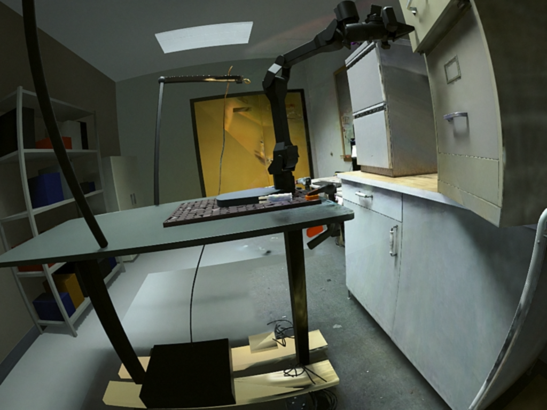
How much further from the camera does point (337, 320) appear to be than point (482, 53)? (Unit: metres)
1.15 metres
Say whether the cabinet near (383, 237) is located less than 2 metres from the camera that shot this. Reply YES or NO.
YES
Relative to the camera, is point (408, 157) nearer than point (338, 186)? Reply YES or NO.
YES
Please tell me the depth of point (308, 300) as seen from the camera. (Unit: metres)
1.72 metres
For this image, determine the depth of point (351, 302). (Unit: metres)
1.62 metres
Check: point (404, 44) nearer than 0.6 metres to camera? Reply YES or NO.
NO
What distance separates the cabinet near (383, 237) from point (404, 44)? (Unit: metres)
0.95 metres
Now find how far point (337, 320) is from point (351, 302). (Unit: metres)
0.22 metres
